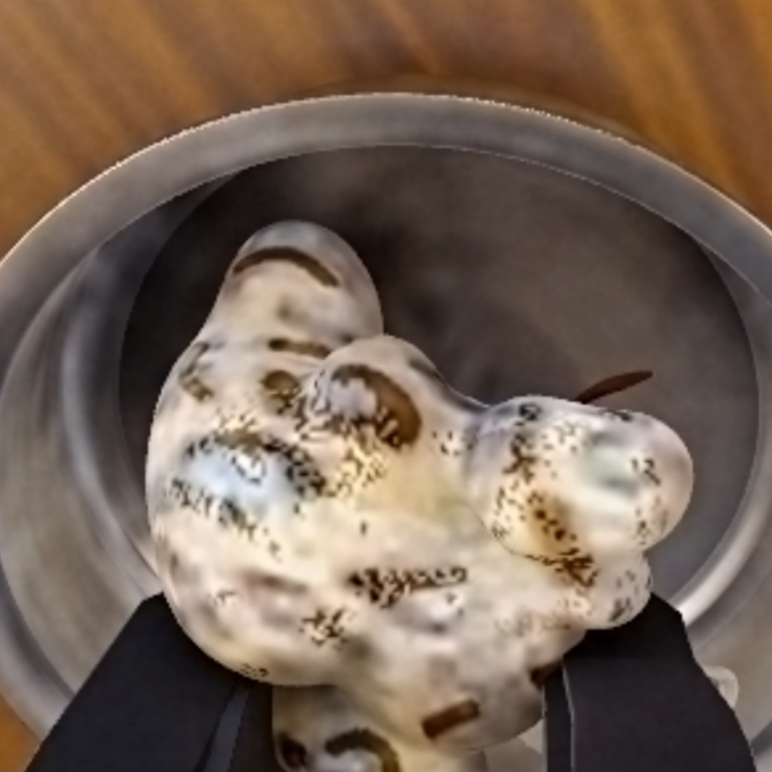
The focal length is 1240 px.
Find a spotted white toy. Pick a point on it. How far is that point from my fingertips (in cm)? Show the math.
Where the fingertips would meet: at (417, 652), depth ~ 13.4 cm
Spotted white toy: at (358, 617), depth ~ 10.5 cm
Ahead = object depth - fingertip depth = 10.5 - 13.4 = -2.9 cm
Right of the fingertips ~ -0.3 cm
Down from the fingertips ~ -0.7 cm
Distance = sqrt(ahead**2 + right**2 + down**2) = sqrt((-2.9)**2 + (-0.3)**2 + (-0.7)**2) = 3.0 cm
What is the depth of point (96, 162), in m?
0.14
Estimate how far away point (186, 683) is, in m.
0.11
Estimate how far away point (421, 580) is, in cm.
10.8
